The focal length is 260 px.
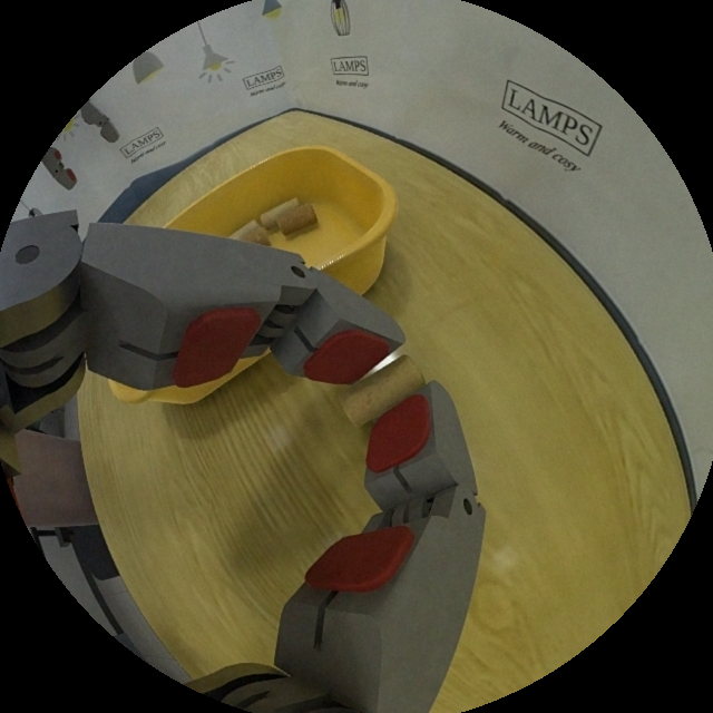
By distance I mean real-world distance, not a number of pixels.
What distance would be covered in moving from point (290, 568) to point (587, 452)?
227 millimetres

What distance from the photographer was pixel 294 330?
0.304ft

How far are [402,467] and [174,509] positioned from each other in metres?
0.21

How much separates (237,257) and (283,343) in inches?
1.66

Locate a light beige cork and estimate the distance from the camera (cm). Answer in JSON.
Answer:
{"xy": [400, 381], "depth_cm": 11.6}

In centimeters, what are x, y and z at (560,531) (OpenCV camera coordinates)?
(14.4, 12.3, 10.8)

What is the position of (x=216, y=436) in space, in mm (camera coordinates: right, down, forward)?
(-106, 61, 169)

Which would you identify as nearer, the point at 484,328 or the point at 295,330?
the point at 295,330

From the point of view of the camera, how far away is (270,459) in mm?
158

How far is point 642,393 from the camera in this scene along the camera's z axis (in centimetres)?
12.1

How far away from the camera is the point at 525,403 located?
0.14 metres

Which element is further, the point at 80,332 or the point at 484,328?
the point at 484,328

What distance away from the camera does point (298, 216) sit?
0.20m

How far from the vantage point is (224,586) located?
126 millimetres

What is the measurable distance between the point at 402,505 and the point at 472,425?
90mm

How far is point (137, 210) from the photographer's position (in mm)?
367

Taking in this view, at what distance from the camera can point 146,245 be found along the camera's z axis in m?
0.04

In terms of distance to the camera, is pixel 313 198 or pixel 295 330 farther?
pixel 313 198

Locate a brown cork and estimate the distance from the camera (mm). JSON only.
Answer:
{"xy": [293, 216], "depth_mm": 199}
